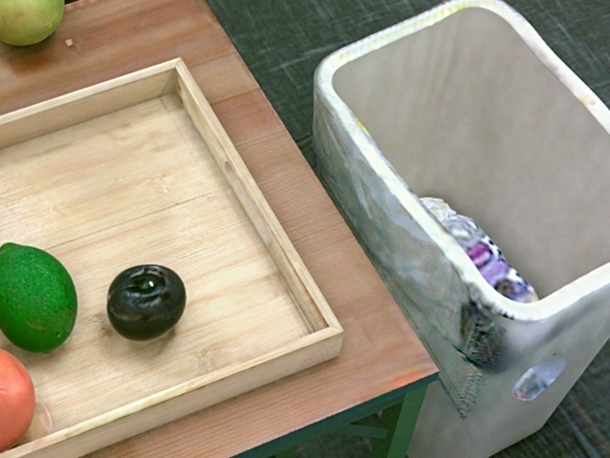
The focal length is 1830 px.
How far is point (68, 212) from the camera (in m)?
1.44
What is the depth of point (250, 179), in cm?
143.5
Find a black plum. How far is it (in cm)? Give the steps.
Position in the image: (143, 302)
Opposite edges: (106, 302), (185, 302)
Apparent size = 185 - 106 = 79 px
True size ≈ 5.9 cm
Depth = focal length * true size / apparent size = 1830 * 5.9 / 79 = 136.7 cm
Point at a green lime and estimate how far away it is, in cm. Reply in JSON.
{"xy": [29, 321], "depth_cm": 132.7}
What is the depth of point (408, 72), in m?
1.75
